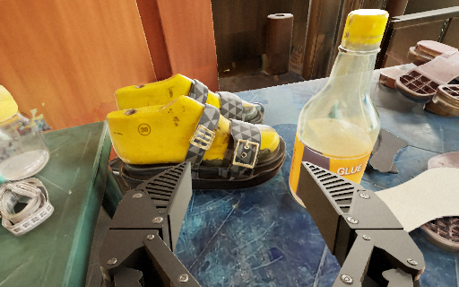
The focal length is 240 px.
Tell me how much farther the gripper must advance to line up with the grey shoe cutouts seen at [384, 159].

Projected onto the approach axis, the distance from the fingertips to the grey shoe cutouts seen at [384, 159] comes to 19.6 cm.

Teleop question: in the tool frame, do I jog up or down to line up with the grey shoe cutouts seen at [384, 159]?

To aim directly at the grey shoe cutouts seen at [384, 159], the end effector must shift, in its own frame, down.

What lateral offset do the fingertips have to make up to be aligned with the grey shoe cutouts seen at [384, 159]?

The lateral offset of the grey shoe cutouts seen at [384, 159] from the gripper fingertips is 24.7 cm right.

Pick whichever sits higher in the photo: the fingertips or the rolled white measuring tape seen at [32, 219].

In the photo, the fingertips appear higher than the rolled white measuring tape seen at [32, 219].

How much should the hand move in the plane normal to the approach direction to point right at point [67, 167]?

Aligning the claw with point [67, 167] in the gripper's own frame takes 32.1 cm left and 10.4 cm down.

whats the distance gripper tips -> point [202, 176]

Right now, point [202, 176] is 17.7 cm from the gripper tips.

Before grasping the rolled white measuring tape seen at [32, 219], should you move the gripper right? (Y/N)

N

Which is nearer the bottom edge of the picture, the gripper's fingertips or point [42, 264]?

Point [42, 264] is closer to the bottom edge than the gripper's fingertips.

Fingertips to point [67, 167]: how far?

Measured at the fingertips, my distance to point [67, 167] is 41.5 cm.

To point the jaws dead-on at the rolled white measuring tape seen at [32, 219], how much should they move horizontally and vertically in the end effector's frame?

The sideways and vertical offset from the gripper's axis to the rolled white measuring tape seen at [32, 219] is 29.5 cm left and 13.0 cm down.

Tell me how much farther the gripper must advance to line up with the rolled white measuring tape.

The remaining forward travel before the fingers are even with the rolled white measuring tape is 11.6 cm.

